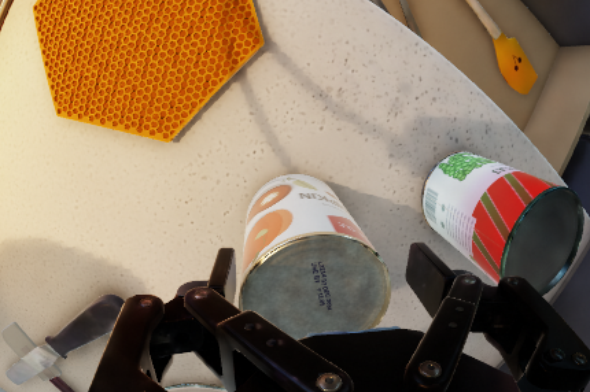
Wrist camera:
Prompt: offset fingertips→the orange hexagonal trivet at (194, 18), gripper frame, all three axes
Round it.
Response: left: 3 inches, up: 5 inches, forward: 3 inches

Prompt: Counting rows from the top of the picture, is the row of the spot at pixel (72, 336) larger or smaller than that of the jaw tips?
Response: larger

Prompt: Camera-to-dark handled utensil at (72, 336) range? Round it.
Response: 11 inches

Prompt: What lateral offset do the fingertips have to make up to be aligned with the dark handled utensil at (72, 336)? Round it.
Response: left: 9 inches

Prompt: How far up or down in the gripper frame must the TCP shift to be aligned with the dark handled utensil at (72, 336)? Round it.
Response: down: 5 inches

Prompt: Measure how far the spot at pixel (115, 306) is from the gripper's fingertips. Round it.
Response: 8 inches

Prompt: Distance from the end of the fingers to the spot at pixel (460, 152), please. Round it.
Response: 6 inches

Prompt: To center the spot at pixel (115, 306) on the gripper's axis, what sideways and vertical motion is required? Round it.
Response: left: 6 inches, down: 4 inches

